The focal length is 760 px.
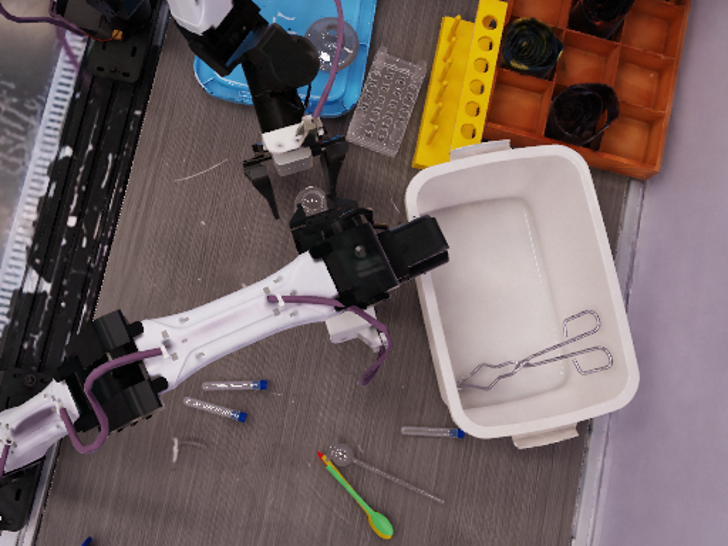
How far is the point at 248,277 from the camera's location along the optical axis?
105.9 centimetres

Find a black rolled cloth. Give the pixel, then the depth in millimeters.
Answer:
(576,107), 1086 millimeters

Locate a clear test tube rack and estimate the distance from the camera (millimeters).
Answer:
(370, 105), 1074 millimeters

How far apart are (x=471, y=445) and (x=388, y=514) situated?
0.146m

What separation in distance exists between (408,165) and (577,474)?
495 mm

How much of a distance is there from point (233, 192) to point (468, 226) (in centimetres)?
33.7

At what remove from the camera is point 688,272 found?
970mm

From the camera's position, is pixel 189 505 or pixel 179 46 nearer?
pixel 189 505

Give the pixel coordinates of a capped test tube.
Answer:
(435, 432)

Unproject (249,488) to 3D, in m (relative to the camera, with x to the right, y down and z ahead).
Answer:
(-0.153, 0.288, 1.021)

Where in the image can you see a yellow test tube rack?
(441,125)

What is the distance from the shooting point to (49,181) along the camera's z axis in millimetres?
1051

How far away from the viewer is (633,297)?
3.671 feet

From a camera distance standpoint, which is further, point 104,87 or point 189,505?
point 104,87

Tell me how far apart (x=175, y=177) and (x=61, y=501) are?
0.458 metres

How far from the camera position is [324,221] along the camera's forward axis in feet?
2.845

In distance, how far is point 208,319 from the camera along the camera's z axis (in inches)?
26.05

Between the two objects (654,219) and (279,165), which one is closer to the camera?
(279,165)

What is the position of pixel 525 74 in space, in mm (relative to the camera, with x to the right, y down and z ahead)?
(230, -282, 1086)

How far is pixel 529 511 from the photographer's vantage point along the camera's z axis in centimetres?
104.9

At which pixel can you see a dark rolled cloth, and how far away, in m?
[529, 33], 1.086 m

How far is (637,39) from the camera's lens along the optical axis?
3.793 ft

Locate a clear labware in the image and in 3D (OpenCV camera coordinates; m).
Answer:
(339,450), at (-0.033, 0.234, 1.010)
